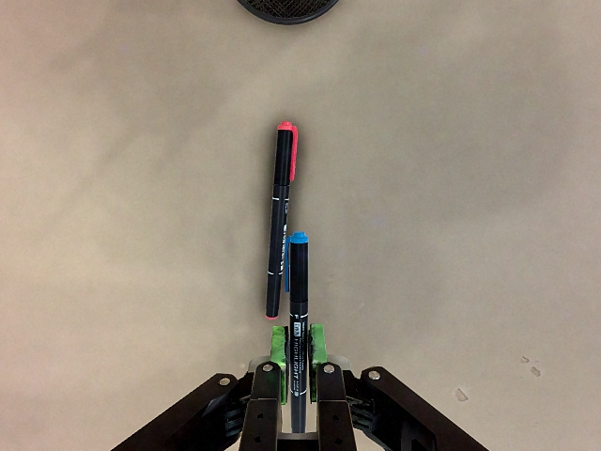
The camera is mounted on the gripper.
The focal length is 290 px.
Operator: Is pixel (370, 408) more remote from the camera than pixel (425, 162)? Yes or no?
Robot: no
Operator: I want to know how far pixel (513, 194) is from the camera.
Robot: 19.5 cm.
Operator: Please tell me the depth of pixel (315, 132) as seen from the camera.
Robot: Around 18.8 cm.
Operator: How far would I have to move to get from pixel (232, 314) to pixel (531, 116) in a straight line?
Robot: Estimated: 24.1 cm.
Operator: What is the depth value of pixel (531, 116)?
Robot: Pixel (531, 116) sits about 18.6 cm away.
